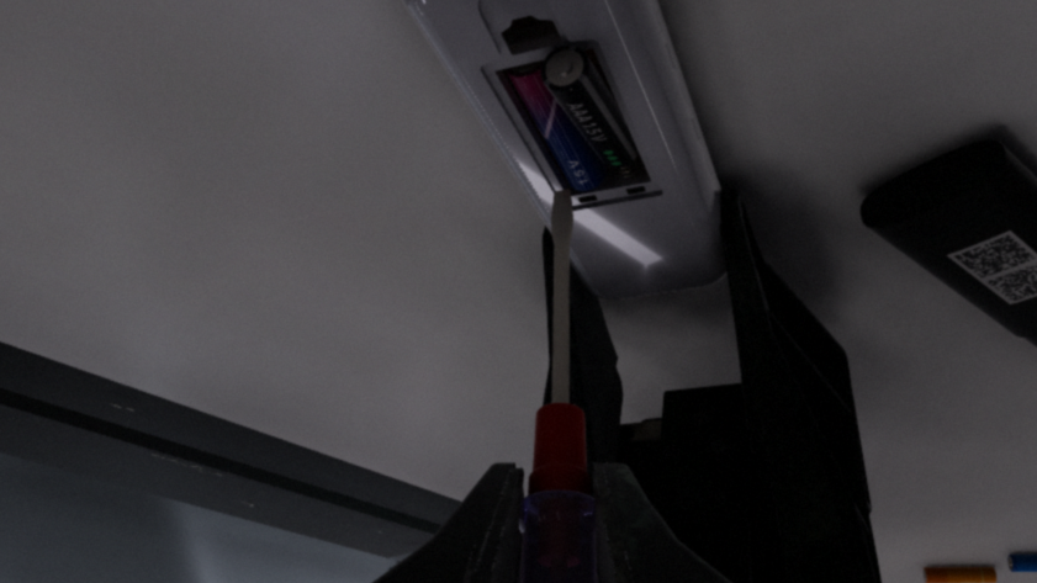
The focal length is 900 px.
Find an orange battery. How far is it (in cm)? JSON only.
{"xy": [983, 576], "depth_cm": 58.4}
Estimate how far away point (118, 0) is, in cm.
20.2
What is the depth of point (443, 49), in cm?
18.3
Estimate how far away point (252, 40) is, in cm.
21.1
